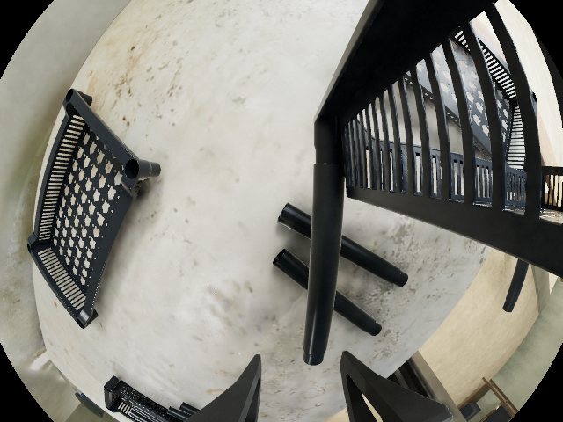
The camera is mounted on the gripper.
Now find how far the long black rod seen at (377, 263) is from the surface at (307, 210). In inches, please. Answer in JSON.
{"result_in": 3}
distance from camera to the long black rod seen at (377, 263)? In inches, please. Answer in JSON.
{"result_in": 7}
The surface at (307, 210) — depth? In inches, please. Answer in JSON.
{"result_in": 7}
